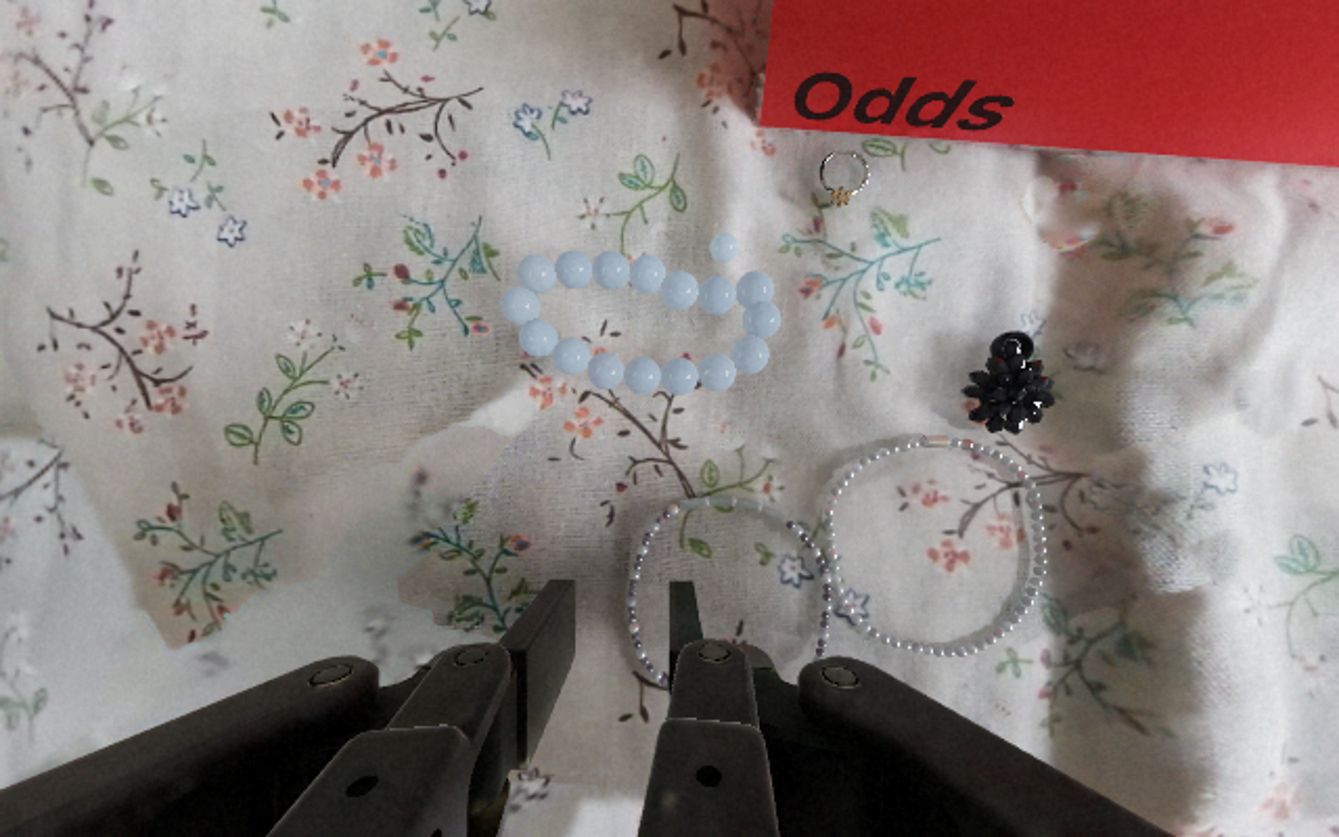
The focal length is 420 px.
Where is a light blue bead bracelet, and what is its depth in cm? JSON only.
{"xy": [540, 333], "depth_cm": 12.0}
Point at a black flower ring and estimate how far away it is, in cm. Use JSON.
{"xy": [1005, 409], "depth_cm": 11.7}
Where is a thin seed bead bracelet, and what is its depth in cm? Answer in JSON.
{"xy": [655, 676], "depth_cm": 12.1}
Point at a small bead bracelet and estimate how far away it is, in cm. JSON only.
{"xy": [858, 465], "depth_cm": 12.1}
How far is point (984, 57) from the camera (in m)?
0.100
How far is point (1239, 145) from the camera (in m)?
0.114
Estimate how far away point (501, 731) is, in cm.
6.8
